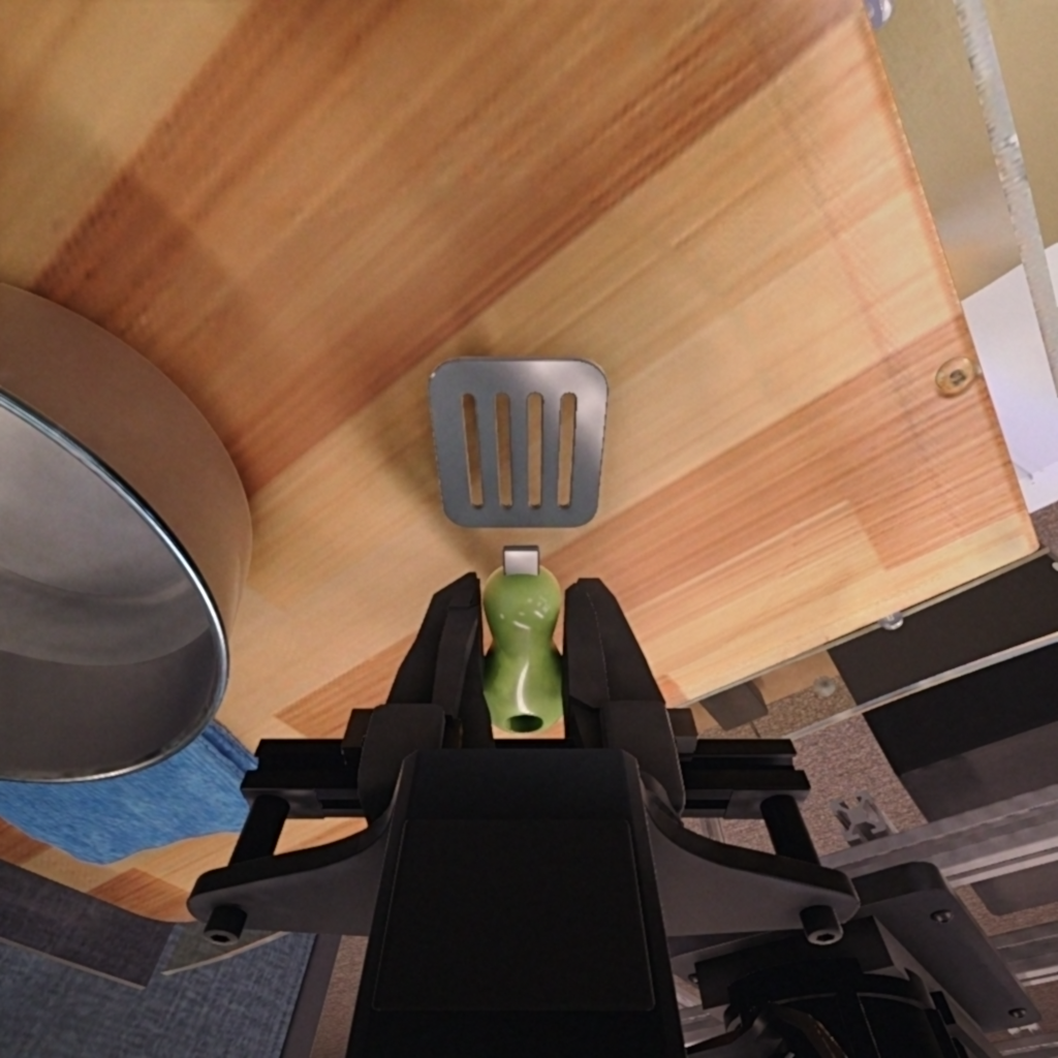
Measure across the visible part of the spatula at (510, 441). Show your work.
True size ~ 3.3 cm
Endpoints: (433, 441), (604, 441)
Size in the image = 604 - 433 = 171 px
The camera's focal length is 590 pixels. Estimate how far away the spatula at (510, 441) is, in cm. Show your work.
Depth = focal length * true size / size in the image = 590 * 3.3 / 171 = 11.4 cm
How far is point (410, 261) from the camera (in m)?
0.117
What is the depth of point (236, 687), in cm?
18.9
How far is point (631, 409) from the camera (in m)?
0.134
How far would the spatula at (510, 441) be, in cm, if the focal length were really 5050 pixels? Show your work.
Depth = focal length * true size / size in the image = 5050 * 3.3 / 171 = 97.5 cm
